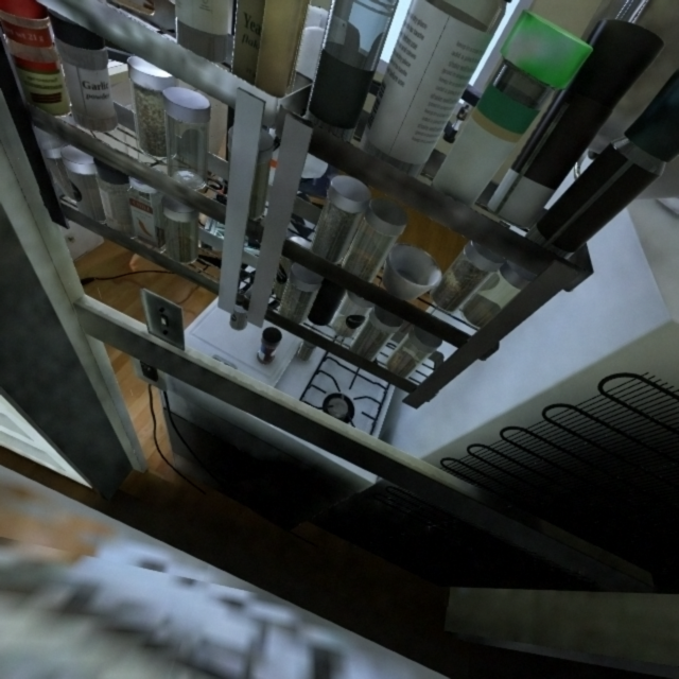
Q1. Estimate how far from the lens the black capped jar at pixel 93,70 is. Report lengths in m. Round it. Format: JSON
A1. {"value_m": 0.36}

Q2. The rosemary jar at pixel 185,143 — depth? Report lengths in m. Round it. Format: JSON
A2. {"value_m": 0.36}

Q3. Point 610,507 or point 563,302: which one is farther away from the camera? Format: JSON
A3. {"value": "point 610,507"}

